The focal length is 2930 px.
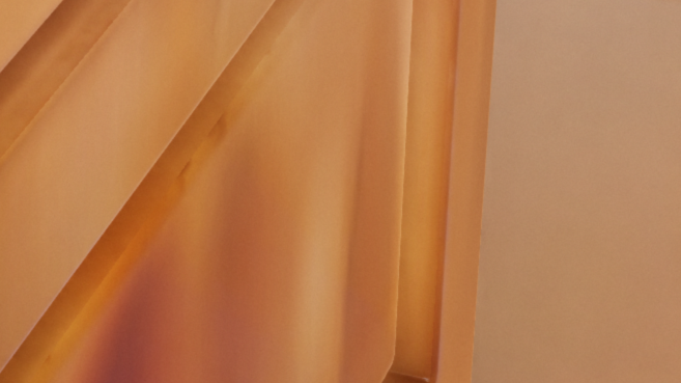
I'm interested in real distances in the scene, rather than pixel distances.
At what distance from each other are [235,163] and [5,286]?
12.9 centimetres

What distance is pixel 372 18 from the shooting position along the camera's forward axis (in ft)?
2.17

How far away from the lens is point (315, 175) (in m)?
0.64

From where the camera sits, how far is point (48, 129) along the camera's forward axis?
46.2 centimetres

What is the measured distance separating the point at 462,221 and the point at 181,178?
230 millimetres

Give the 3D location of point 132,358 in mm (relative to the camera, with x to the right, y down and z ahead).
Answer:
(-39, 31, 543)

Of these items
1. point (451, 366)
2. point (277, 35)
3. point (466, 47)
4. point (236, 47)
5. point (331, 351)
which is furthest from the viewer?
point (451, 366)

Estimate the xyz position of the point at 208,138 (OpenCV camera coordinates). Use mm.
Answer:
(-25, -10, 564)

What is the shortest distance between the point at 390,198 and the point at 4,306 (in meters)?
0.26

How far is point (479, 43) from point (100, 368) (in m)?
0.25

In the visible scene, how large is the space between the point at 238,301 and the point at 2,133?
0.16 meters

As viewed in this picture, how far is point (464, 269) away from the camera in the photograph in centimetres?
78.8

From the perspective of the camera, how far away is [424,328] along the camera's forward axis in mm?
772

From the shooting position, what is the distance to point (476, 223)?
31.13 inches

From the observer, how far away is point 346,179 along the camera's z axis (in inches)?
26.28

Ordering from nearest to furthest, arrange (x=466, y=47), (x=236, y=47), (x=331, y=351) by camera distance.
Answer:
(x=236, y=47) → (x=331, y=351) → (x=466, y=47)

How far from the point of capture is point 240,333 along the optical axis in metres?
0.61

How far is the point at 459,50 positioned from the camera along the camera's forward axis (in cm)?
72.9

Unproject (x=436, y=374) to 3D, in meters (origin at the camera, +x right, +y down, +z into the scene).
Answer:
(0.026, 0.049, 0.781)

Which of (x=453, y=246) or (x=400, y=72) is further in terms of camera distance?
(x=453, y=246)

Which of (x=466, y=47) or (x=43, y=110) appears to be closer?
(x=43, y=110)

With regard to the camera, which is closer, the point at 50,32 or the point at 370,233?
the point at 50,32

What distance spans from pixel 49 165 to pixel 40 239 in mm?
12
